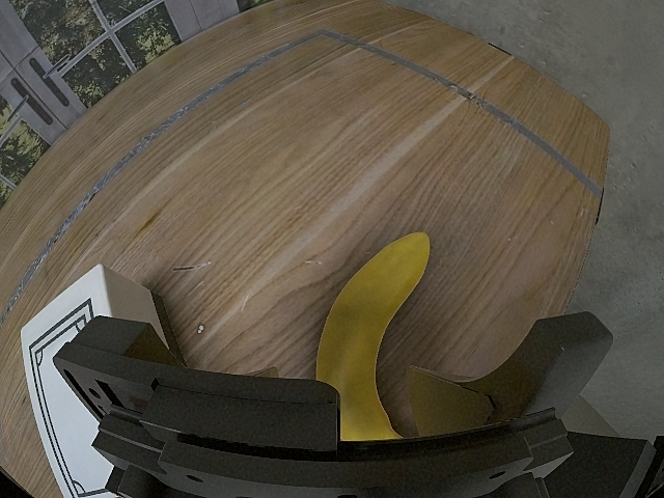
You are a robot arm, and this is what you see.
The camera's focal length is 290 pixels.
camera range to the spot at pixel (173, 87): 13.8 inches.
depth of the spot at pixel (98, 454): 3.8 inches.
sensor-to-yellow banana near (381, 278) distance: 7.2 inches.
